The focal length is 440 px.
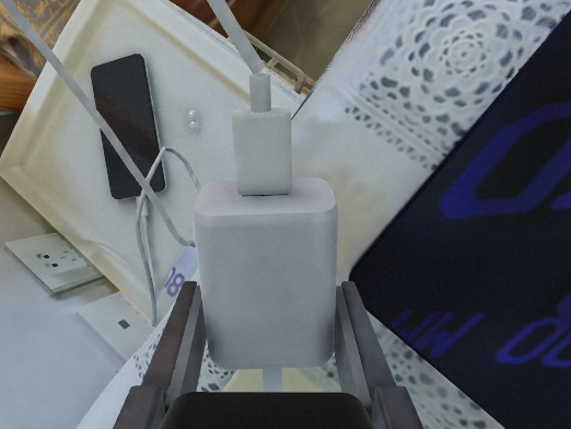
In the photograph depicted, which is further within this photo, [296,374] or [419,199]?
[296,374]

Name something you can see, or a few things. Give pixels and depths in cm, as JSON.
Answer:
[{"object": "white charger plug", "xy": [274, 273], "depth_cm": 11.8}, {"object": "white charging cable", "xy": [58, 65], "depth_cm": 17.3}]

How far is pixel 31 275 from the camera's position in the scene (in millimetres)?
466

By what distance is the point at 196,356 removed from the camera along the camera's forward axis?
0.409 feet

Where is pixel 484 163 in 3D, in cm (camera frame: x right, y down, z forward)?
(9.3, -2.4, 20.8)

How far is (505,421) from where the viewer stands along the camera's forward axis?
218 mm

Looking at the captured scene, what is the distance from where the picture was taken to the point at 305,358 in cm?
13.2

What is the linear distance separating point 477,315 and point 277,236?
0.147 m

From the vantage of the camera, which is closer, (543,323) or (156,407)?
(156,407)

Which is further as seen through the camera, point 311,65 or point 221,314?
point 311,65

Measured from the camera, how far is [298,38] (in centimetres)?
96.9

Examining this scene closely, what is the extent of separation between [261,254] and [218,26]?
787mm

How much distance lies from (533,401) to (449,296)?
0.061 metres

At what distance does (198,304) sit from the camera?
13.3 cm

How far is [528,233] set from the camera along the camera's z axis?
0.206 metres

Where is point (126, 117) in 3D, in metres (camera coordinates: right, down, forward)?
(-0.182, -0.111, 0.491)

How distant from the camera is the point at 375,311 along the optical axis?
23.1 cm

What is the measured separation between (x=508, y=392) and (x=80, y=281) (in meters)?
0.443
